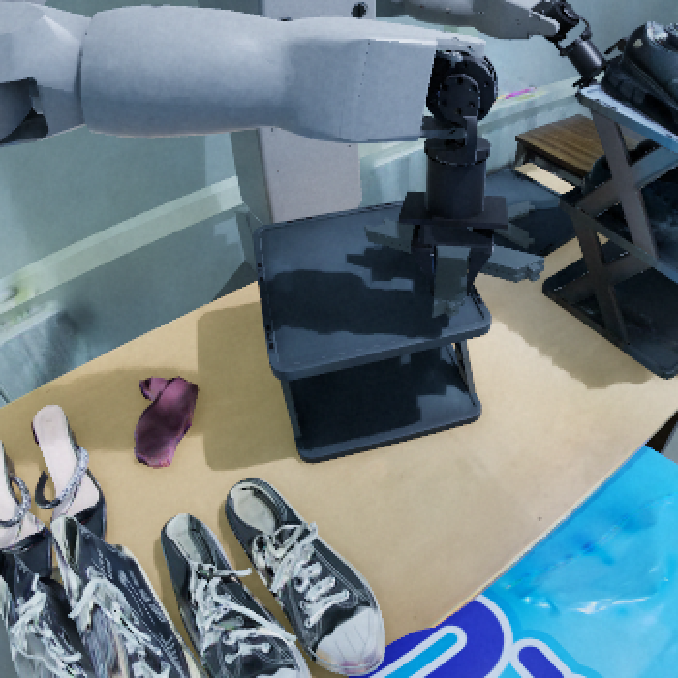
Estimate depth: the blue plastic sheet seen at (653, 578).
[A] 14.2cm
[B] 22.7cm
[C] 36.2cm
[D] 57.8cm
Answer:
D
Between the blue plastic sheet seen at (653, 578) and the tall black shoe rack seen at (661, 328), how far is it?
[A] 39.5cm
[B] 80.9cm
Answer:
A
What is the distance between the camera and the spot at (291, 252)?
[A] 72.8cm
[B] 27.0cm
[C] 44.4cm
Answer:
A
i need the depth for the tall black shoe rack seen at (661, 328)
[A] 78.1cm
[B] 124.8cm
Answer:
A
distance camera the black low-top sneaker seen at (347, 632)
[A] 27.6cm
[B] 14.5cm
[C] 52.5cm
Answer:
C
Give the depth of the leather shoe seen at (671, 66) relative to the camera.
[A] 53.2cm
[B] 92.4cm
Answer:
A
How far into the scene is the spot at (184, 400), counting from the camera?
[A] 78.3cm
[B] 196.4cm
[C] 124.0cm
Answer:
A
